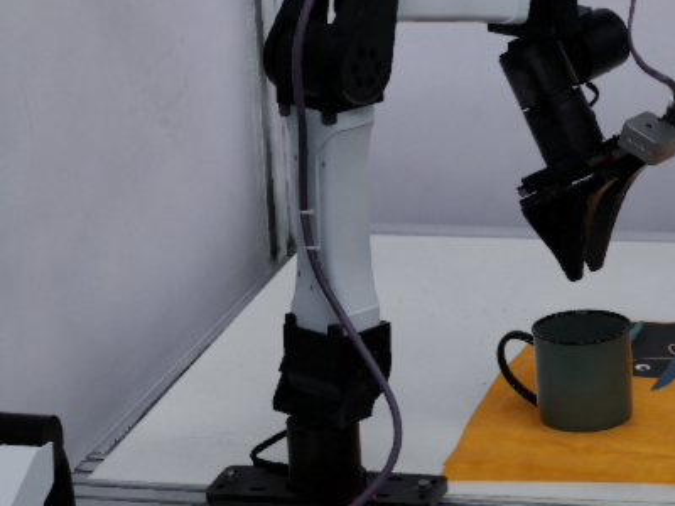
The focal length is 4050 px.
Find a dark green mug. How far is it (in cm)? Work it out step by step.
Position in the image: (603, 392)
Edges: (503, 374), (632, 369)
Apparent size = √((632 − 503)² + (374 − 369)²) = 129 px
True size ≈ 12.1 cm
Distance = focal length × true size ÷ apparent size = 4050 × 12.1 ÷ 129 = 379.9 cm
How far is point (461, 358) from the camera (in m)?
3.831
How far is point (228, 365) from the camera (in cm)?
384.5
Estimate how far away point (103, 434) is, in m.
3.834
